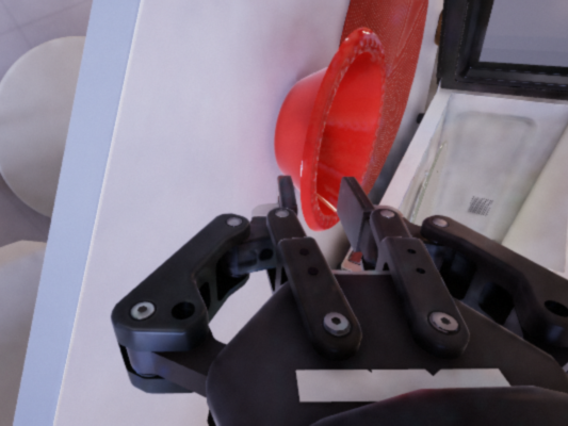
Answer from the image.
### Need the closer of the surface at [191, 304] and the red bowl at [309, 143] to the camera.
Closer: the surface at [191, 304]

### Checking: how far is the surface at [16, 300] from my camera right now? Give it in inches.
It's roughly 14.6 in from the lens.

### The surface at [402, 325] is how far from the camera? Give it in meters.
It's roughly 0.085 m from the lens.

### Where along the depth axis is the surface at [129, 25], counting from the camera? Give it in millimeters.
The camera is 132 mm from the surface at [129, 25].

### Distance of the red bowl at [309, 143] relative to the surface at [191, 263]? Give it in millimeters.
That's roughly 119 mm.

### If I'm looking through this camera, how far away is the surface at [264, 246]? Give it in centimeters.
About 12.4 cm.

